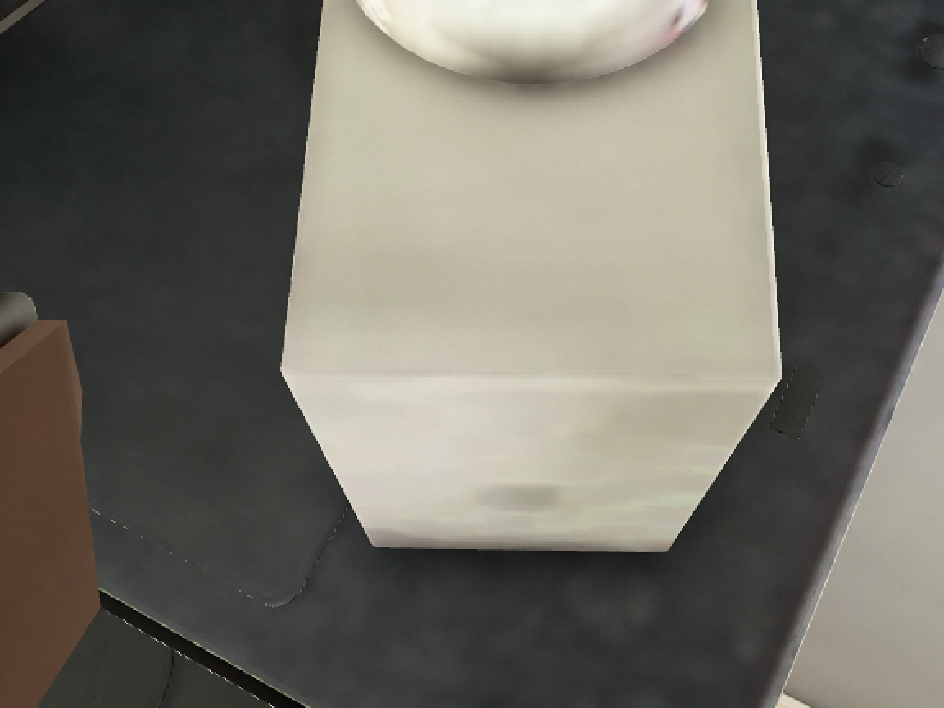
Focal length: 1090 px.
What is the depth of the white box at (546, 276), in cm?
10.4
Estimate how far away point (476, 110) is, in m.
0.112
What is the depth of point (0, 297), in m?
0.078
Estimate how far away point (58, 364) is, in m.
0.077
